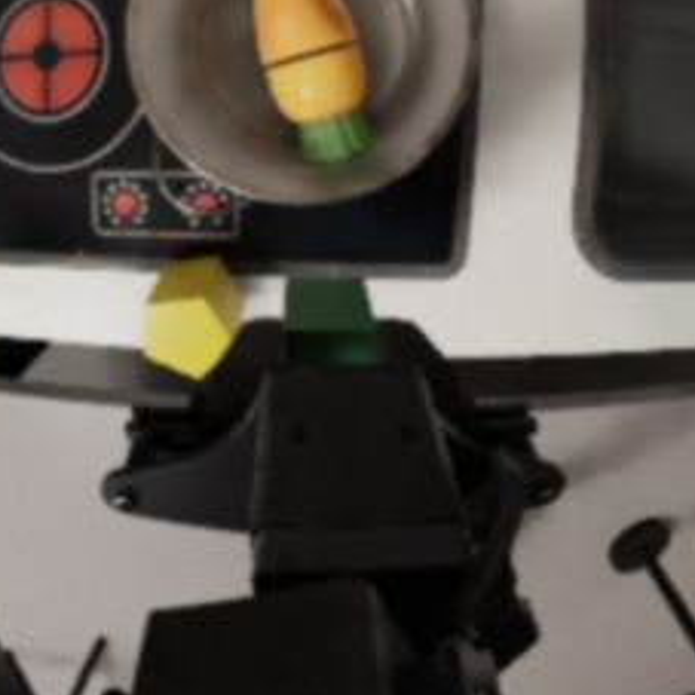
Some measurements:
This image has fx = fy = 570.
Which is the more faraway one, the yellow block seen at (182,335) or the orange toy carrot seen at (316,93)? It's the yellow block.
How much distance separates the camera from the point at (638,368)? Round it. That's 0.96 meters.
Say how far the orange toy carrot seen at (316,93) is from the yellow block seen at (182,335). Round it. roughly 0.11 meters
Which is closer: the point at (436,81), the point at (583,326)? The point at (436,81) is the nearer one.
